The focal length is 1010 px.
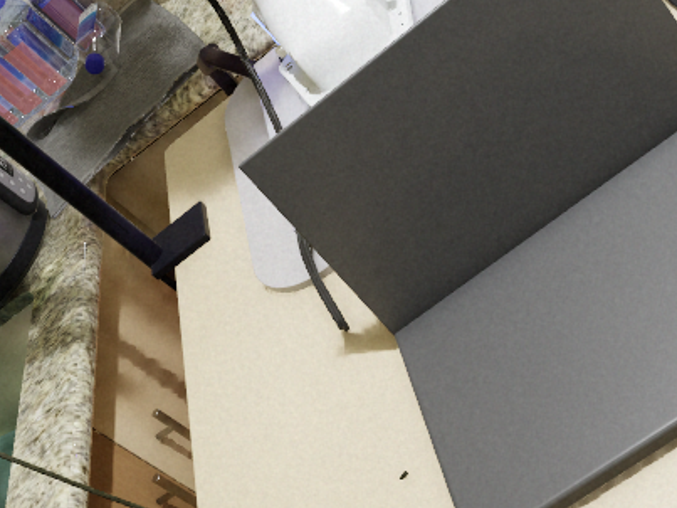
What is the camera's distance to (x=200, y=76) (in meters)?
1.47

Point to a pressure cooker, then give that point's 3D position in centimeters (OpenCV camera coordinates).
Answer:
(4,231), at (-46.3, -3.2, 140.3)

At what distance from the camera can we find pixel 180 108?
1487mm

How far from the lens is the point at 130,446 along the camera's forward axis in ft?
4.15

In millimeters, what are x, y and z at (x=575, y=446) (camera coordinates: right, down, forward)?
(159, 129, 677)

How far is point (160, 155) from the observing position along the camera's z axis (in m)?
1.56

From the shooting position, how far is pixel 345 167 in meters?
0.79

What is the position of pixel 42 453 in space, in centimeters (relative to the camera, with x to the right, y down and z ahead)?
(-32.8, 22.1, 113.1)

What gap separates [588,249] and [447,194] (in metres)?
0.12

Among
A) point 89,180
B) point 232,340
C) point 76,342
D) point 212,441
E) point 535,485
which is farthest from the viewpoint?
point 89,180

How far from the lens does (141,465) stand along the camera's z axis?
4.135 ft

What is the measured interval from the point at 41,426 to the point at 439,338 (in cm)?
56.3

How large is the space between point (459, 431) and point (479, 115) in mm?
240

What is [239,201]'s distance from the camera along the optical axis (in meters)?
1.19

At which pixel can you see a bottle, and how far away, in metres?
[52,9], 1.771 metres

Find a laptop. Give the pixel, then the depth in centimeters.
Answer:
(538, 364), 73.8 centimeters

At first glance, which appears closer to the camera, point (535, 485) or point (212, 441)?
point (535, 485)

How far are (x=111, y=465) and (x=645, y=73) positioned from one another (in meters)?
0.78

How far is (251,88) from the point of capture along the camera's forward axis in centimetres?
132.5

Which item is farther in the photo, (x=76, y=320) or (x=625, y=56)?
(x=76, y=320)
